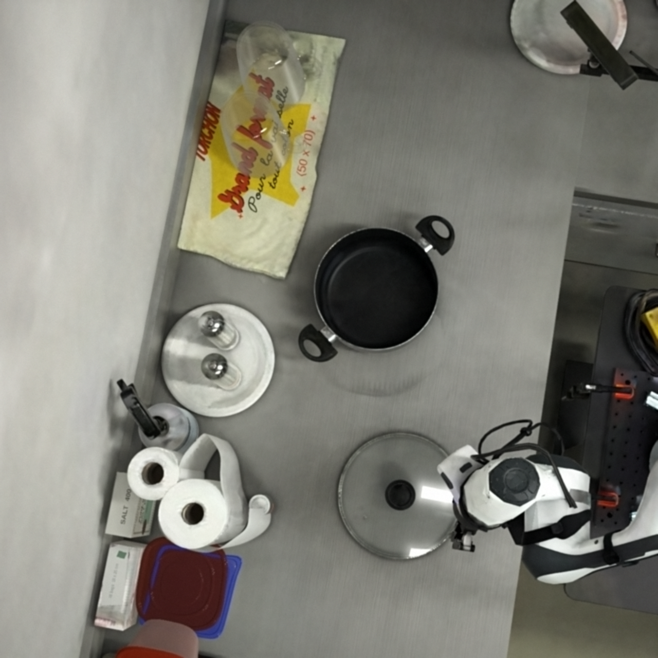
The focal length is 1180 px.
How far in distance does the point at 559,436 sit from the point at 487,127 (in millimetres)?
796

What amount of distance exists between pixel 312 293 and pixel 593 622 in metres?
1.370

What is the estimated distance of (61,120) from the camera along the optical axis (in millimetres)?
1639

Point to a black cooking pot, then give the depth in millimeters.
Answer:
(384, 287), 2399 millimeters

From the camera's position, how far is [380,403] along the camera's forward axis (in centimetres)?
236.9

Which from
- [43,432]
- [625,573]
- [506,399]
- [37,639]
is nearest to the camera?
[43,432]

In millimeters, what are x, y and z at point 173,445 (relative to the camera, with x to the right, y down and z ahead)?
(-295, 222, 2238)

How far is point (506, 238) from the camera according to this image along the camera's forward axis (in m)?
2.401

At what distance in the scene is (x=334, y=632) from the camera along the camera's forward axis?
91.02 inches

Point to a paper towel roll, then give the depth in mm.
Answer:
[221, 502], 2084 mm

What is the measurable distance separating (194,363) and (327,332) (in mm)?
298

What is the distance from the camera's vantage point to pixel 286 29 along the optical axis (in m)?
2.491

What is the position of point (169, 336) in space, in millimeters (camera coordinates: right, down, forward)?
(-324, 16, 2392)

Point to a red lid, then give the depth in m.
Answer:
[180,591], 2.254 m

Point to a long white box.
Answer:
(121,577)

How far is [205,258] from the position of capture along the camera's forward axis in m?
2.432

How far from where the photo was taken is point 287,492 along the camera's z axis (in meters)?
2.355

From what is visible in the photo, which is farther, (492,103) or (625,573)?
(492,103)

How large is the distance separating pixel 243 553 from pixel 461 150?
0.931 m

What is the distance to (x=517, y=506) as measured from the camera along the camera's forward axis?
1671 millimetres

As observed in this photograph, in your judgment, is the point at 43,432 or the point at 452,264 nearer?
the point at 43,432
